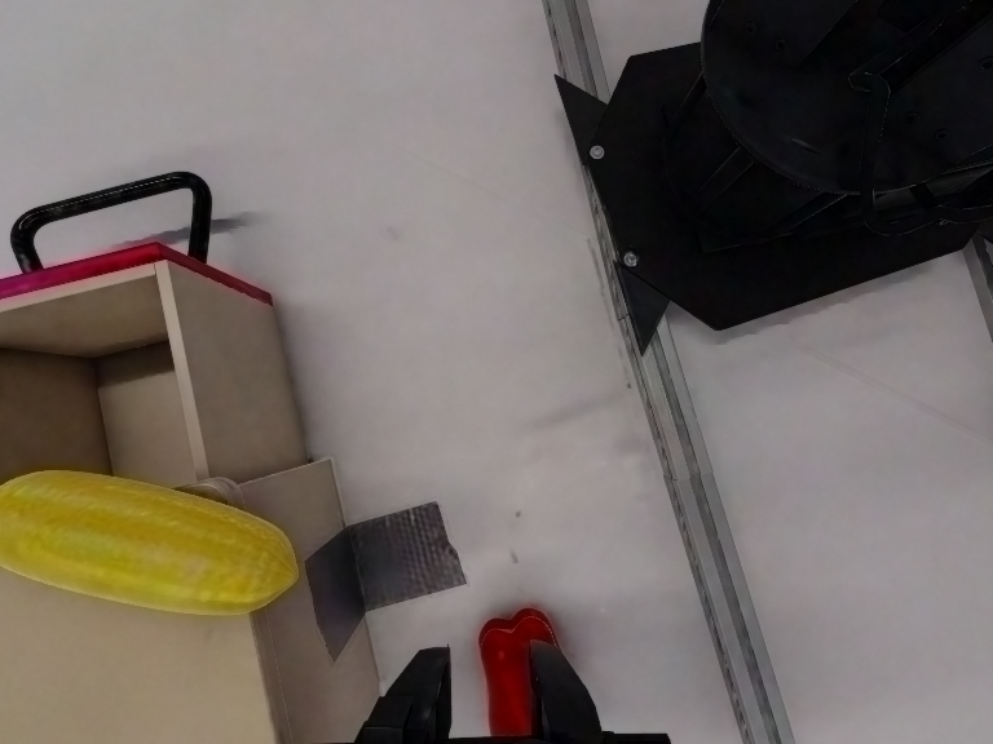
> Identify whether the end effector should move up or down in the wrist image to point at the spot at pixel column 663, row 700.
down
> Report the horizontal and vertical correction that brings the gripper in line with the spot at pixel column 736, row 500. Measure in centimeters. Digits only. Positive means right and up.
14.3, 4.6
> Is the spot at pixel column 736, row 500 beyond where the jaws end up after a 6 centimetres advance along their pointing direction?
Yes.
> L/R offset to the spot at pixel column 928, row 640 from the tips (centimeters)? Digits only. Positive means right.
25.0
> I'm aiming for the spot at pixel column 663, row 700: left or right from here?
right
